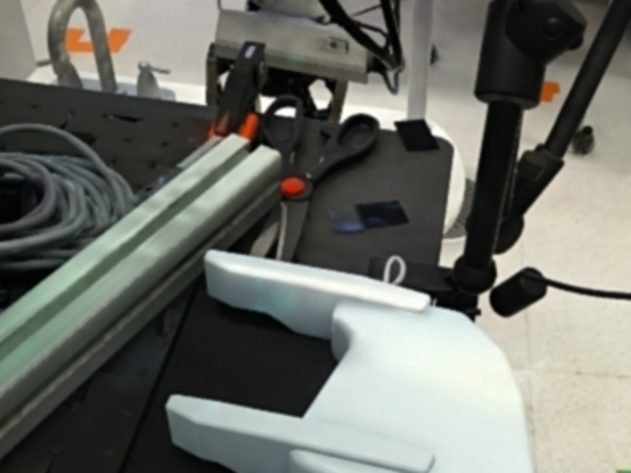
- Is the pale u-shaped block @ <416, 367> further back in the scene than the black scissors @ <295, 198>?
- no
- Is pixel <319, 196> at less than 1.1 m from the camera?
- yes
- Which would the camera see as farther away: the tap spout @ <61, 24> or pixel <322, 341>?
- the tap spout @ <61, 24>
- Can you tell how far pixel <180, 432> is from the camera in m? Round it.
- 0.41 m
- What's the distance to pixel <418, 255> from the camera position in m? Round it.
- 0.56 m
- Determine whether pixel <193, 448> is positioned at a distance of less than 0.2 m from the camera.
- no
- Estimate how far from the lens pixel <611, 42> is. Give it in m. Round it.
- 0.47 m
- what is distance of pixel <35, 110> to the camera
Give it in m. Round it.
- 0.66 m
